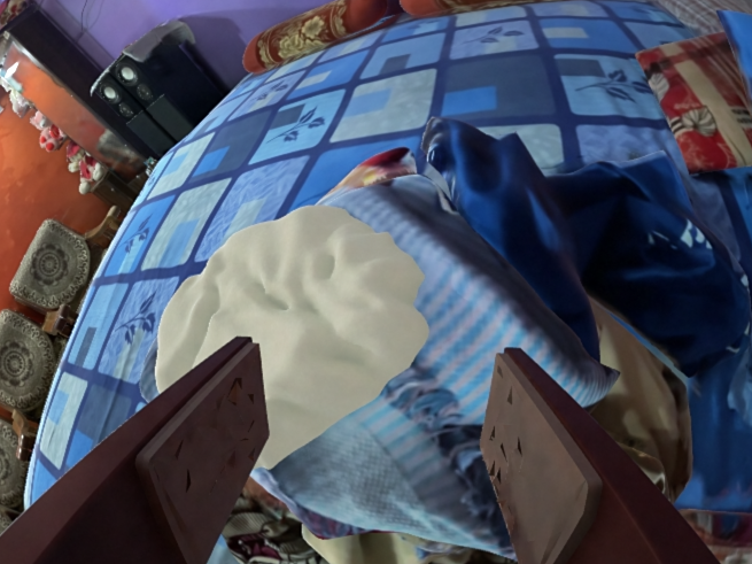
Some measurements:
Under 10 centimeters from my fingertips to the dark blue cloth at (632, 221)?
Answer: no
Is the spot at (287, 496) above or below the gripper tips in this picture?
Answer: below
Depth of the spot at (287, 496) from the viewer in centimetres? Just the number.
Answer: 19.0
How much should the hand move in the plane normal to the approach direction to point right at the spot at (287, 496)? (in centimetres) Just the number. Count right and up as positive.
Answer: -5.6, -11.7
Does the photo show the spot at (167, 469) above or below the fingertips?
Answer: below
